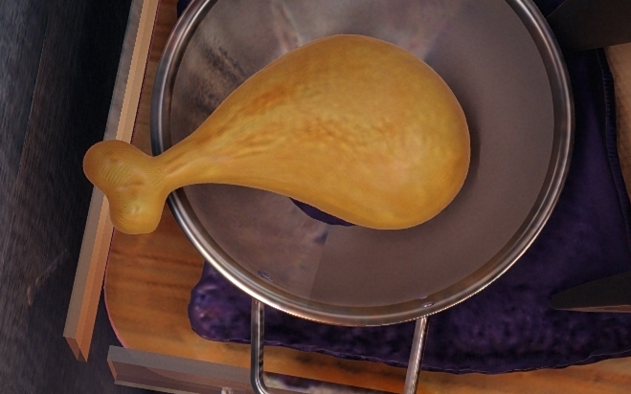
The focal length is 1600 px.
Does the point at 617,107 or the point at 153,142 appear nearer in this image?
the point at 153,142

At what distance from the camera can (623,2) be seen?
1.196 feet

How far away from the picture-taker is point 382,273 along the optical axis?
14.67 inches

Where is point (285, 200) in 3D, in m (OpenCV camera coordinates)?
(-0.007, 0.001, 0.383)

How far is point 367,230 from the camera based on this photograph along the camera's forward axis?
0.382 meters

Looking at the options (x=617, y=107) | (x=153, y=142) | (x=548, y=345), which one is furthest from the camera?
(x=617, y=107)

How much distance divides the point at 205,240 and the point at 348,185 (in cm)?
3.4

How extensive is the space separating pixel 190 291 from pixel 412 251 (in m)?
0.056

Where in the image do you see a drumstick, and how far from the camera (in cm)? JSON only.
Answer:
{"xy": [403, 132], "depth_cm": 35.5}

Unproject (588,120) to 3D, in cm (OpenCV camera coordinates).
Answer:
(6.7, -1.9, 39.2)

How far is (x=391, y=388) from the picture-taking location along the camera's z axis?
0.387 metres

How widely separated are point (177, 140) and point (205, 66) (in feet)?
0.072

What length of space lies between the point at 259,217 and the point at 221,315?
0.081ft

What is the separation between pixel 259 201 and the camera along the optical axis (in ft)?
1.249

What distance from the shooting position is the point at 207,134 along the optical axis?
0.348 m

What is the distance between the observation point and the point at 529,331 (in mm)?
378

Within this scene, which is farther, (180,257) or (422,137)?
(180,257)

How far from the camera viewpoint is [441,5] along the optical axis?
385mm
